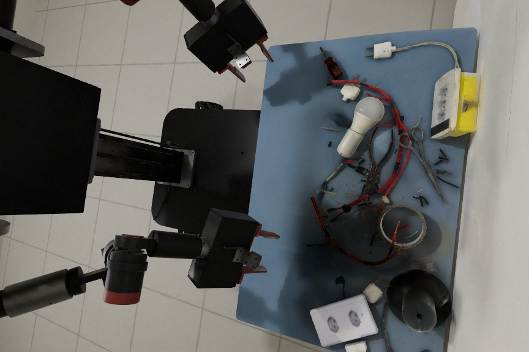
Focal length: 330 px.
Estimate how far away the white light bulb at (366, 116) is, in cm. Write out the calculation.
Real size ≈ 8.0 cm
Endpoints: (358, 133), (376, 97)
Size in pixels = √((376 − 358)² + (133 − 97)²) = 40 px
Depth = focal length × real size / size in pixels = 330 × 8.0 / 40 = 66.0 cm
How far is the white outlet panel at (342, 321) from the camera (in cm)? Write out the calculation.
Real size ≈ 12.4 cm
Endpoints: (315, 330), (371, 312)
Size in pixels = √((371 − 315)² + (330 − 312)²) = 59 px
Depth = focal length × real size / size in pixels = 330 × 12.4 / 59 = 69.4 cm
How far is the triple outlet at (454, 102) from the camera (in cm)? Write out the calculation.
Real size ≈ 12.3 cm
Endpoints: (452, 136), (458, 68)
Size in pixels = √((458 − 452)² + (136 − 68)²) = 68 px
Depth = focal length × real size / size in pixels = 330 × 12.3 / 68 = 59.7 cm
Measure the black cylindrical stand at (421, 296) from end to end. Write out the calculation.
Real size ≈ 11.2 cm
Endpoints: (398, 319), (439, 279)
Size in pixels = √((439 − 398)² + (319 − 279)²) = 57 px
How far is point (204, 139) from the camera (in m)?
1.45
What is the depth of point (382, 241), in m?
0.68
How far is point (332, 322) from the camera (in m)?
0.69
